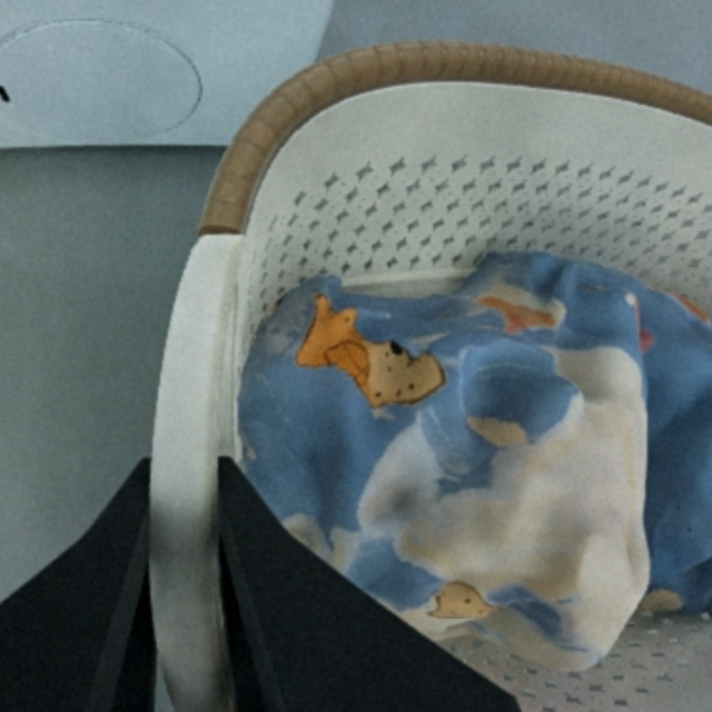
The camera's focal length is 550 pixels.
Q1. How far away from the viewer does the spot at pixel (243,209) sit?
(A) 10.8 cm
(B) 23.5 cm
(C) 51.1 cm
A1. A

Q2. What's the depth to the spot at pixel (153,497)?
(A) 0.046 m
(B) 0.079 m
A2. B

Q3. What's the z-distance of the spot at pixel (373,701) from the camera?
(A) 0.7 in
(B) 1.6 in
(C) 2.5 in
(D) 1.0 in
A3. B

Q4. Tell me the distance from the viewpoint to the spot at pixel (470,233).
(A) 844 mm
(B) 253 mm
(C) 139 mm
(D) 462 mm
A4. B

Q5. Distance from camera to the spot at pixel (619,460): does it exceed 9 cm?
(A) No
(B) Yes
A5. B

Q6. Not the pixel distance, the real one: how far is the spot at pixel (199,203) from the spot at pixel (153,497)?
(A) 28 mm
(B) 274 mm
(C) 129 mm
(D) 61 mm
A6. B

